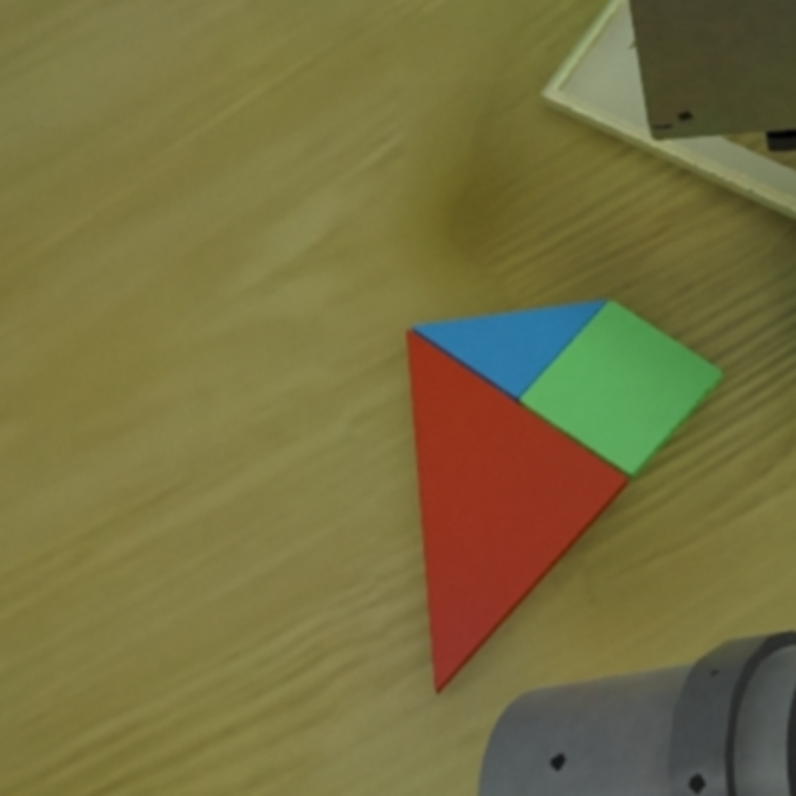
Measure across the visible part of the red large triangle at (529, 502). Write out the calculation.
Real size ~ 5.6 cm
Edges: (421, 511), (617, 496)
Apparent size = sqrt((617 - 421)**2 + (511 - 496)**2) = 197 px
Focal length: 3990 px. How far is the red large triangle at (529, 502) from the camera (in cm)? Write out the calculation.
Distance = focal length * real size / apparent size = 3990 * 5.6 / 197 = 113.4 cm
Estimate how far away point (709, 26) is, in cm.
99.8
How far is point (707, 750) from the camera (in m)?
0.73
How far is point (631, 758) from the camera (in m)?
0.74
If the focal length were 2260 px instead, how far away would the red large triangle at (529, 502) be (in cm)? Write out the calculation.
Distance = focal length * real size / apparent size = 2260 * 5.6 / 197 = 64.2 cm
